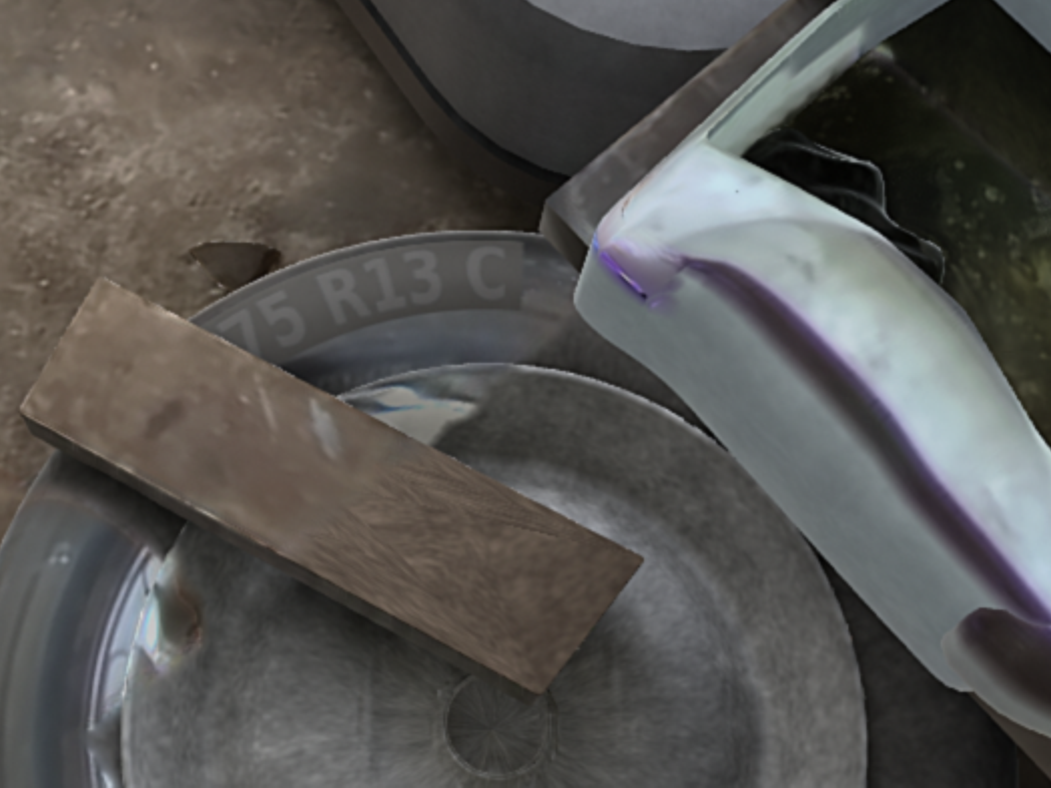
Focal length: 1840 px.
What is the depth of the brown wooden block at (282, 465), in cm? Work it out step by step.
Physical span ≈ 30.7 cm
Edges: (58, 343), (589, 633)
Span in the image = sqrt((589 - 58)^2 + (633 - 343)^2) = 605 px
Depth = focal length * physical span / span in the image = 1840 * 30.7 / 605 = 93.4 cm
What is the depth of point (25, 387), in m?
1.143
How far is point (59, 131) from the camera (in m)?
1.199
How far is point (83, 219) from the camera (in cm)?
118.1
